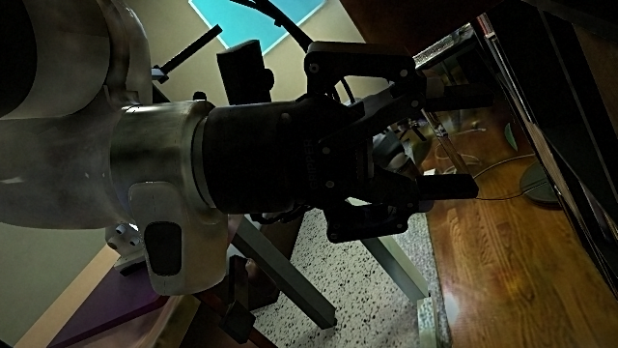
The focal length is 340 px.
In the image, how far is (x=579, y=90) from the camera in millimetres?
321

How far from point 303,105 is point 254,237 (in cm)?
130.2

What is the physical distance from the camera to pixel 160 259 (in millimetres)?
197

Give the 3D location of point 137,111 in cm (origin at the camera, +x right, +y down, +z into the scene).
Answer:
(-11.0, -4.0, 21.7)

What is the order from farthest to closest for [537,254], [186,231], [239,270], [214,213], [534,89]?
[537,254], [534,89], [239,270], [214,213], [186,231]

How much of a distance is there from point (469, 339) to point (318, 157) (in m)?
1.302

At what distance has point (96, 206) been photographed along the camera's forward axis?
0.218m

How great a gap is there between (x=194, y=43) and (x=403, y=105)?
1.018 metres

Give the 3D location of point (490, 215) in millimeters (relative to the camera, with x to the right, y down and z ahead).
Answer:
(847, 192, 1585)

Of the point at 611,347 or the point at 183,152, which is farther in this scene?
the point at 611,347

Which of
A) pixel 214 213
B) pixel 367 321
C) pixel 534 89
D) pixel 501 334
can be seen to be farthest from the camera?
pixel 367 321

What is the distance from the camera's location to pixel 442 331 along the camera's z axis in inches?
50.92

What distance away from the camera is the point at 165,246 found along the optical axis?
0.651 feet

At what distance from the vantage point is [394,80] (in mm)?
183

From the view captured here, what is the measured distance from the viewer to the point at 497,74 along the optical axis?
0.966m

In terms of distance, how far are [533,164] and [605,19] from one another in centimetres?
167.8

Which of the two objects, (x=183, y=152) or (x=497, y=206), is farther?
(x=497, y=206)

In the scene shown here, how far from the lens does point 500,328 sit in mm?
1180

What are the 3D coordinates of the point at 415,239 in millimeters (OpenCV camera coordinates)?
(554, 339, 1760)

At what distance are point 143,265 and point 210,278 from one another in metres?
0.452

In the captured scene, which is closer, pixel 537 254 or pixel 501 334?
pixel 501 334

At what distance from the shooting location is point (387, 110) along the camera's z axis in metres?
0.193

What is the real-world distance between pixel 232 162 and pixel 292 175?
42 mm
